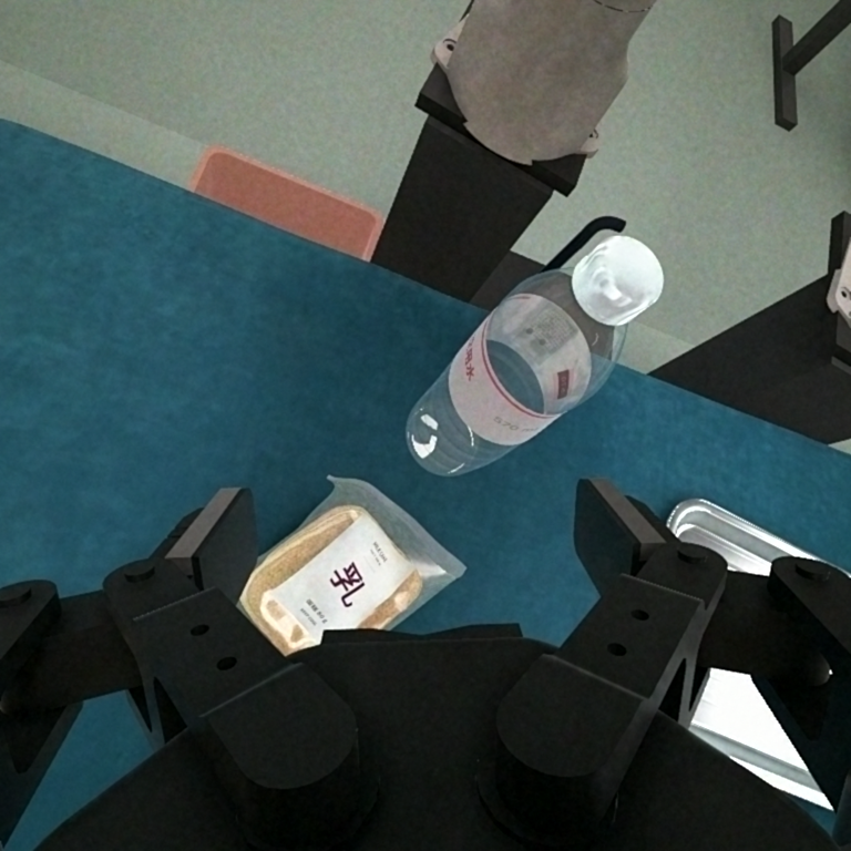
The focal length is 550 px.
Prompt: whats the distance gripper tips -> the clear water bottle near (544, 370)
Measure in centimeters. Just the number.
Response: 11.9

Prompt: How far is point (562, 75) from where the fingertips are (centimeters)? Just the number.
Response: 44.6

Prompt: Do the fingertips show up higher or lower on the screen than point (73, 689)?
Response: higher

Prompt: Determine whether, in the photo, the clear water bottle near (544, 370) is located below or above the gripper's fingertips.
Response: above

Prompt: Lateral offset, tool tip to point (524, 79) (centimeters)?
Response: right: 9.8

